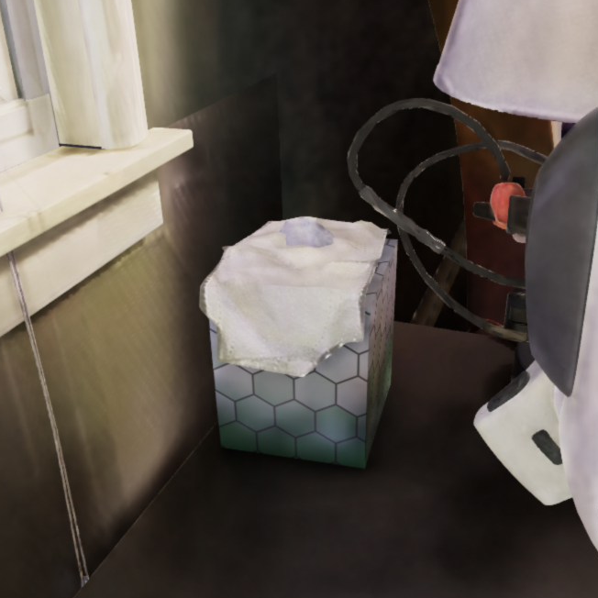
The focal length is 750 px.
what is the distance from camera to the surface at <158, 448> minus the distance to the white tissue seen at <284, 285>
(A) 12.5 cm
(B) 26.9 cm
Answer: (B) 26.9 cm
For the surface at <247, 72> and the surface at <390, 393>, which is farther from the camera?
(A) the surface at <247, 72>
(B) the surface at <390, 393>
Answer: (A) the surface at <247, 72>
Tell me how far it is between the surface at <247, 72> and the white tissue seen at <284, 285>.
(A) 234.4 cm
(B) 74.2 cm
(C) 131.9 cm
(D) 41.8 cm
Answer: (D) 41.8 cm
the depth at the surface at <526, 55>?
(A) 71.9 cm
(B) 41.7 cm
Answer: (B) 41.7 cm
